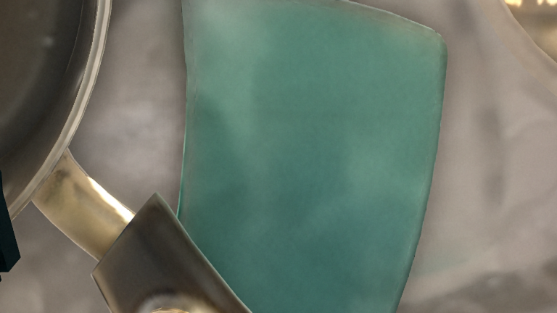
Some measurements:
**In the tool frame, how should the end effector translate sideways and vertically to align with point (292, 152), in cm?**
The alignment correction needed for point (292, 152) in the tool frame is 0.3 cm right and 2.0 cm down.

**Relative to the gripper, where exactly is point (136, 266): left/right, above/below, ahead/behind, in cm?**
Go 3.3 cm left, 3.2 cm down and 2.4 cm forward.

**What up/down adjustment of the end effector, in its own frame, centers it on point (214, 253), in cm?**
Moving 5.3 cm down aligns it.

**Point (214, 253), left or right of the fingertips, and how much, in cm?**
That's 2.1 cm left.

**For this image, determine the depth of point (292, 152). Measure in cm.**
I'd estimate 14.1 cm.

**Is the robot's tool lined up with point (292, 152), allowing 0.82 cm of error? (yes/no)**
No

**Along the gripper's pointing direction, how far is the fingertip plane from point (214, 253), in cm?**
Estimated 5.9 cm.

